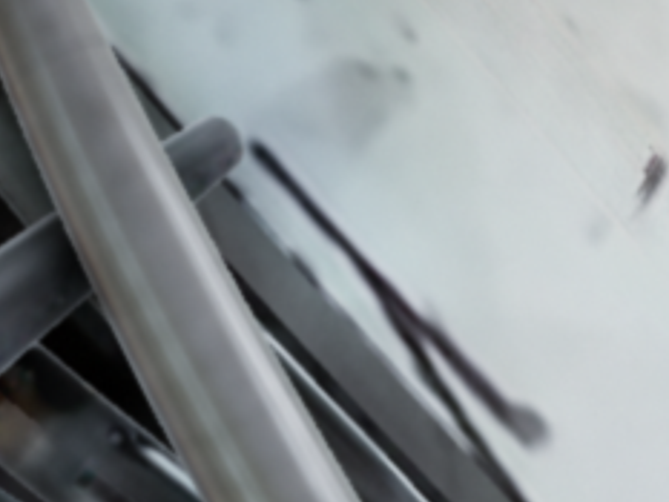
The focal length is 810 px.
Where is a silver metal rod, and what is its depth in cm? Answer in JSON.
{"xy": [73, 144], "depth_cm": 7.5}
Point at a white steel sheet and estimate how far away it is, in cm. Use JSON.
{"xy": [538, 193], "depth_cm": 12.7}
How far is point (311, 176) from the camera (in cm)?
11.0
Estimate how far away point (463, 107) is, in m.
0.13
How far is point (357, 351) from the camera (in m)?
0.11
